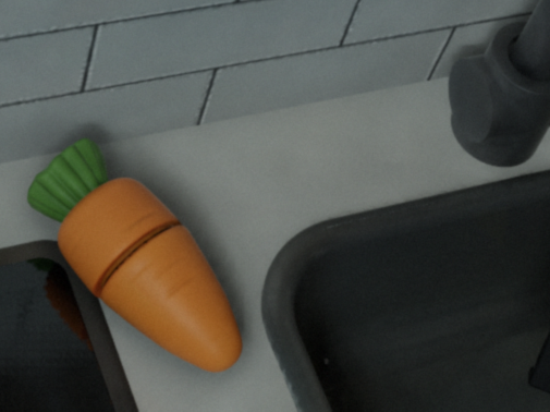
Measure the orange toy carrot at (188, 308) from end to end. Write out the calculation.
Physical size ≈ 4.9 cm
Edge pixels: (132, 252), (238, 359)
Size in pixels = √((238 - 132)² + (359 - 252)²) = 151 px
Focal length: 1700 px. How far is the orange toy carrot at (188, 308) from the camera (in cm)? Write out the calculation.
Distance = focal length × physical size / size in pixels = 1700 × 4.9 / 151 = 55.2 cm
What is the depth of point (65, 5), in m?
0.538
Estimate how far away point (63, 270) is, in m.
0.576
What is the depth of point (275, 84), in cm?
62.9
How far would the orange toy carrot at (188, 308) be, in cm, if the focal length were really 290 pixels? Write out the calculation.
Distance = focal length × physical size / size in pixels = 290 × 4.9 / 151 = 9.4 cm
